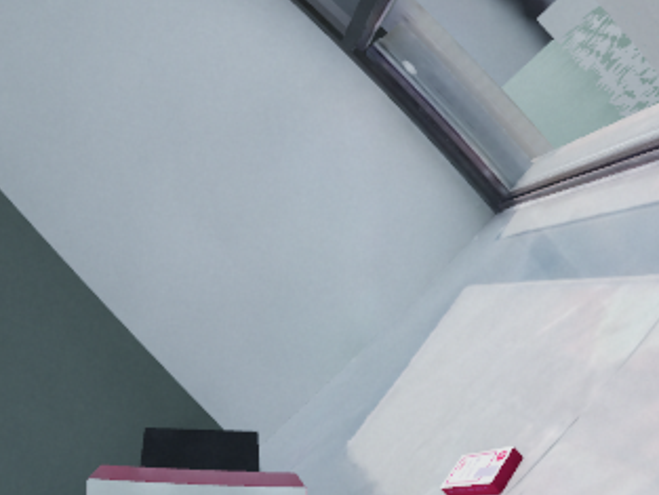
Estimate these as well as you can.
z offset the spot at pixel x=316, y=22 from the spot at pixel x=196, y=460 = 108.8 cm
the spot at pixel x=523, y=192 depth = 120.9 cm
closer to viewer the spot at pixel x=217, y=447 vs the spot at pixel x=249, y=493 = The spot at pixel x=249, y=493
Euclidean the spot at pixel x=249, y=493–the spot at pixel x=316, y=22 = 130.2 cm
3D distance between the spot at pixel x=523, y=192 and the spot at pixel x=196, y=460 = 108.1 cm
